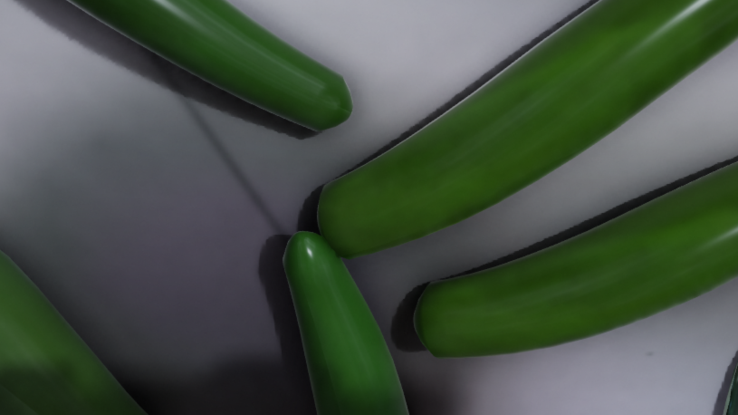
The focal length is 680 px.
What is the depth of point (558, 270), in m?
0.14
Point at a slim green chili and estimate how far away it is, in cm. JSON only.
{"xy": [324, 293], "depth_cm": 14.1}
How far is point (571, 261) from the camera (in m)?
0.14
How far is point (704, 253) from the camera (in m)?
0.13
